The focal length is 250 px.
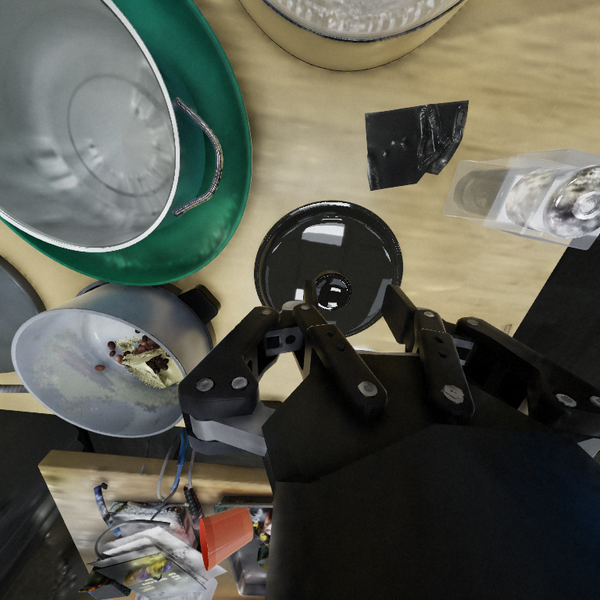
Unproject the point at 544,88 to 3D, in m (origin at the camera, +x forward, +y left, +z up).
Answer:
(0.157, -0.151, 0.130)

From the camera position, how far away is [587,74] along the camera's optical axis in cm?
15.3

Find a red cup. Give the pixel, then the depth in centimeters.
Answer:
(220, 541), 44.4 centimeters

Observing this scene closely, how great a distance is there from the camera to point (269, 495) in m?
0.513

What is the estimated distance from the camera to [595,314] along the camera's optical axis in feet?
3.683

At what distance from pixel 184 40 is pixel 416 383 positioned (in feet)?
0.702

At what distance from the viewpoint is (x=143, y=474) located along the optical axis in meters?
0.480

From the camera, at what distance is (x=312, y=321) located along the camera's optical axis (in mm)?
112

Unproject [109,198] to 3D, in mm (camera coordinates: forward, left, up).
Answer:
(183, 137, 73)

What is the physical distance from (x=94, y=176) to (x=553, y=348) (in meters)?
1.725

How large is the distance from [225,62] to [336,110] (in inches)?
2.72

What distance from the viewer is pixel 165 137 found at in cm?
16.5

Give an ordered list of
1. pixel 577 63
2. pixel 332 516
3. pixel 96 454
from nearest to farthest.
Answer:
pixel 332 516 → pixel 577 63 → pixel 96 454

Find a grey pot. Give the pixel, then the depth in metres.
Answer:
(171, 313), 0.194 metres

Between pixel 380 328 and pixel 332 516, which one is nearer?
pixel 332 516

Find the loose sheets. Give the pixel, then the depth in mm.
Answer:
[163, 538], 518 mm

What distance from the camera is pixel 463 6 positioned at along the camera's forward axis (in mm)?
141

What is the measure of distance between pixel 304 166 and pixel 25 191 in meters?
0.172

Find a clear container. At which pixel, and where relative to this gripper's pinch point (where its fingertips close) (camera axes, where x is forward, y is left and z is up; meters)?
(540,202), offset (-0.060, -0.074, 0.039)

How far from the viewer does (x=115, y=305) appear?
170 millimetres
